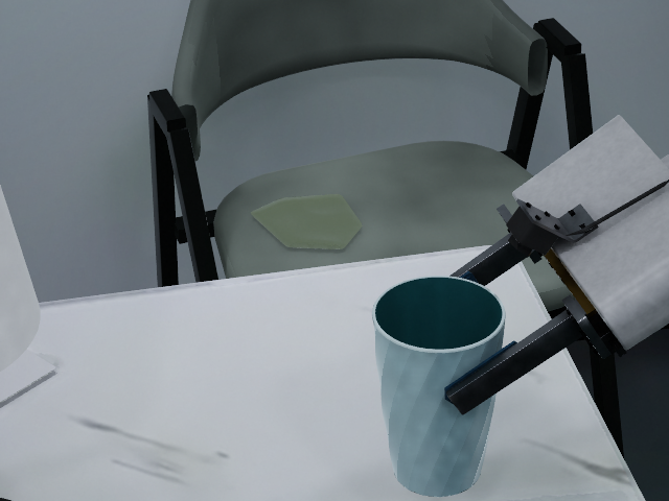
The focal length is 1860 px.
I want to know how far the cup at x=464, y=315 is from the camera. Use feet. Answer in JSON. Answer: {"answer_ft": 4}
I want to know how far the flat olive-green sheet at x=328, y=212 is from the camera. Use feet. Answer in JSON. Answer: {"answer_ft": 7}
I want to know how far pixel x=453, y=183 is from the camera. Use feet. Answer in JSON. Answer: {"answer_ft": 7}
